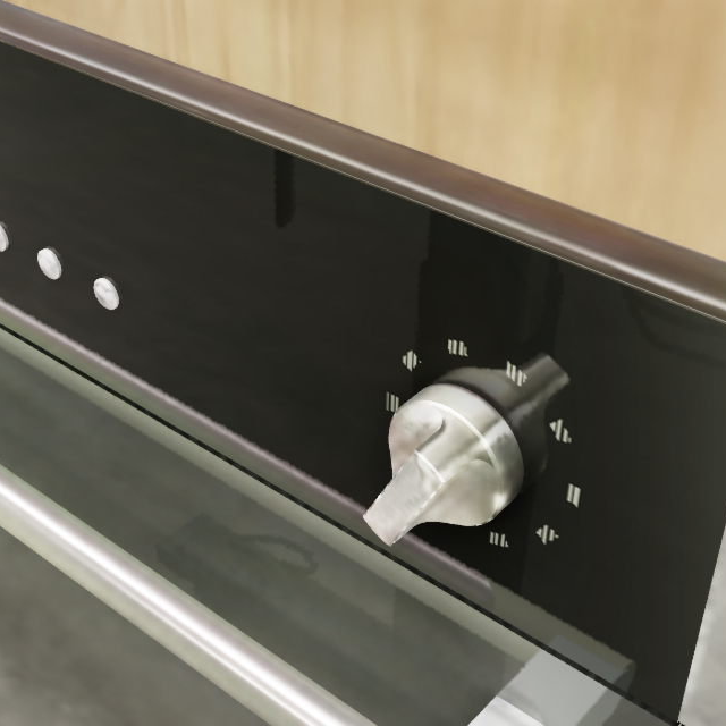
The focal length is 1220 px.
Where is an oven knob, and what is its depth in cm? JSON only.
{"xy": [449, 456], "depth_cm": 29.7}
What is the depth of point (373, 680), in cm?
40.8
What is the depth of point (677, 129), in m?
0.272
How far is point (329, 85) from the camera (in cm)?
33.6
